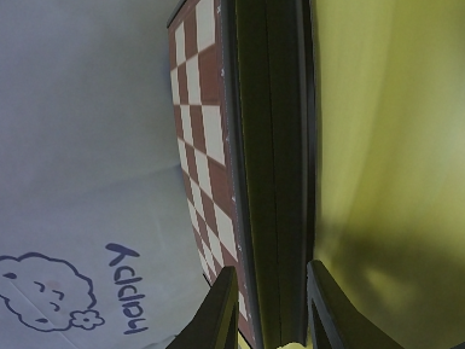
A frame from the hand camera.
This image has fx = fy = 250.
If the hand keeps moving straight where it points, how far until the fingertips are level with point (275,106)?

35mm.

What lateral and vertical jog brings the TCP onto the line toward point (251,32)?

Left by 7mm; up by 89mm.

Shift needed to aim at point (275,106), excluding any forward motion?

Right by 3mm; up by 59mm.

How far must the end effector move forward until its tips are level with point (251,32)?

38mm.

